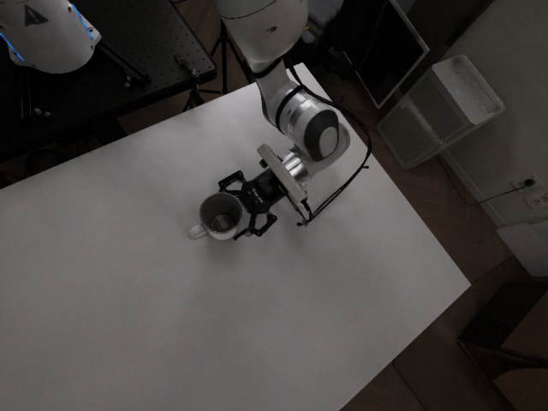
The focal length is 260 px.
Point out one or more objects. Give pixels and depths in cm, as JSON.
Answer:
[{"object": "air cleaner", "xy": [458, 101], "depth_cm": 120.7}, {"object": "white cup", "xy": [214, 222], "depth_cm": 61.9}]

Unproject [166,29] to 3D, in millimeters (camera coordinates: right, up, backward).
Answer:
(-292, 479, -710)

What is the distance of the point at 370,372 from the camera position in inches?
23.31

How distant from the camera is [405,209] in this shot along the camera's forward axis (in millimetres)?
728

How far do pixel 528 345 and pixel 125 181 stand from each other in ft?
5.165

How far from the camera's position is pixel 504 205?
1563mm

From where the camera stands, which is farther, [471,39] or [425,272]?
[471,39]

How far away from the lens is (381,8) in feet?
3.375

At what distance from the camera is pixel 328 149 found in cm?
52.6

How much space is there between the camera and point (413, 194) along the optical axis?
63.69 inches

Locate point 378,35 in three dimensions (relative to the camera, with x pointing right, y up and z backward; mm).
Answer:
(563, 912, -1400)

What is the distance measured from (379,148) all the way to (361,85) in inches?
19.47

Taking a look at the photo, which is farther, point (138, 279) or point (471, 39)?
point (471, 39)

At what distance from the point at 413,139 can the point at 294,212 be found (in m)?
1.176

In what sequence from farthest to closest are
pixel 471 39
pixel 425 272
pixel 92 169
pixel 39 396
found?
pixel 471 39 → pixel 425 272 → pixel 92 169 → pixel 39 396

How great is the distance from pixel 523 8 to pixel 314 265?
1.460 metres

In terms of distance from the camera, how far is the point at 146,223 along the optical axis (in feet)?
1.988

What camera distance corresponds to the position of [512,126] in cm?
134.4
